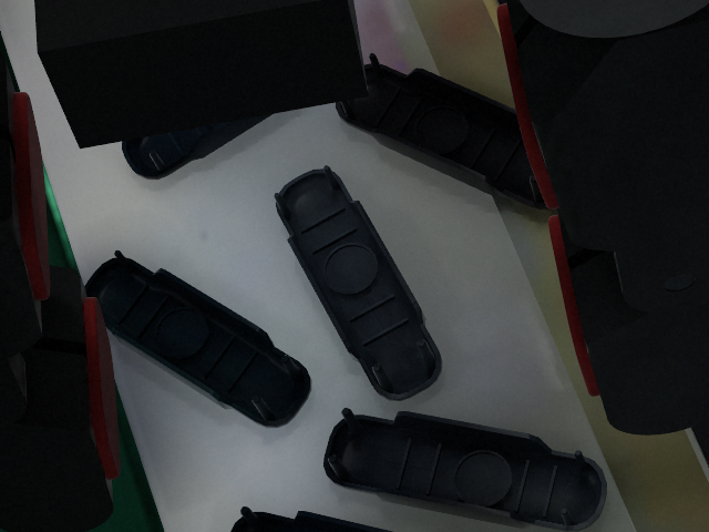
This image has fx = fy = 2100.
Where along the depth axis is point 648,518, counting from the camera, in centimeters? 64.8 cm
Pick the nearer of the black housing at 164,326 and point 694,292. Point 694,292
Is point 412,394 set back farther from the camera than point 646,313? Yes
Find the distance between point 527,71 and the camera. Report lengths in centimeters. 34.7 cm
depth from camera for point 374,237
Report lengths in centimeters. 69.1 cm
